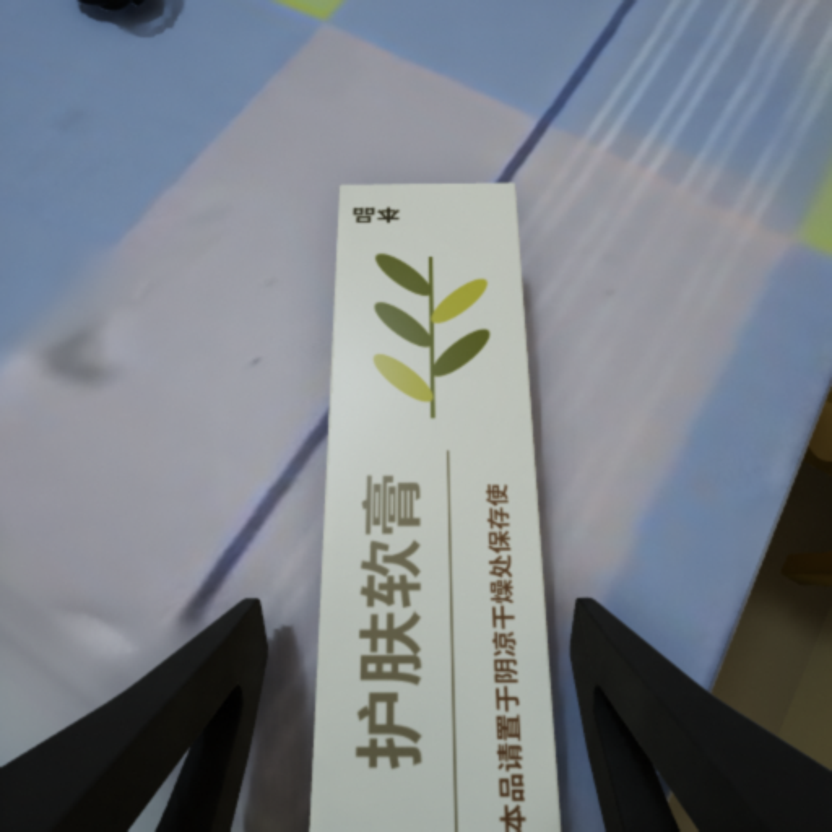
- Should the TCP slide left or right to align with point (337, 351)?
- Left.
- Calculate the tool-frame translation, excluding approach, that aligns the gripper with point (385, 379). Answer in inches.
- 0.2 inches left / 1.7 inches up.
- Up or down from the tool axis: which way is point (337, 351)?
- Up.
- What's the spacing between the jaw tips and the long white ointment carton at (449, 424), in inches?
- About 1.5 inches.
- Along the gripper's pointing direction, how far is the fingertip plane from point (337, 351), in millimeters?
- About 20 millimeters.
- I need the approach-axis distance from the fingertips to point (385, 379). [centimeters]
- About 1.6 centimeters.
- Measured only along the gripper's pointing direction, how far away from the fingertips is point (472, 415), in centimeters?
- About 1.2 centimeters.
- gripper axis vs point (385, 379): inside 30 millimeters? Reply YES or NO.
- NO.
